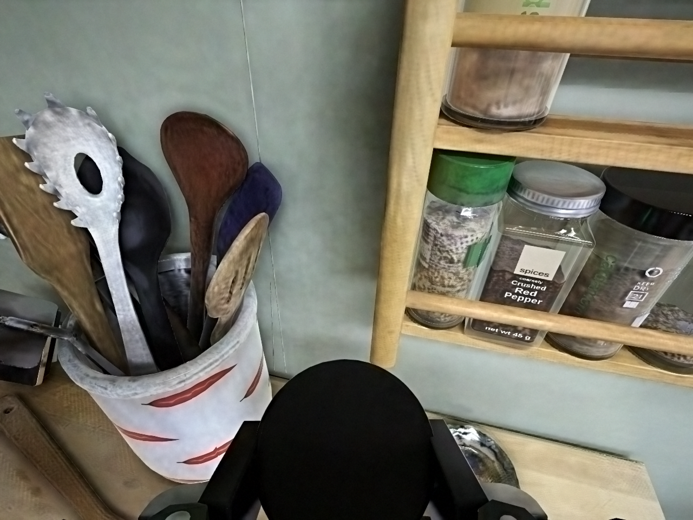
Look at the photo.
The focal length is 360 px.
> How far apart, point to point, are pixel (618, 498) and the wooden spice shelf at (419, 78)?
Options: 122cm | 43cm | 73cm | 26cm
43cm
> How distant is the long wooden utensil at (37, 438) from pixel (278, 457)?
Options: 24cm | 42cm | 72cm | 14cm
42cm
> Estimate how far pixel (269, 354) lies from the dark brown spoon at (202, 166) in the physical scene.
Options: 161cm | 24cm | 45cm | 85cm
24cm
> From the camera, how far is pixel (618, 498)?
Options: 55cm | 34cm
34cm
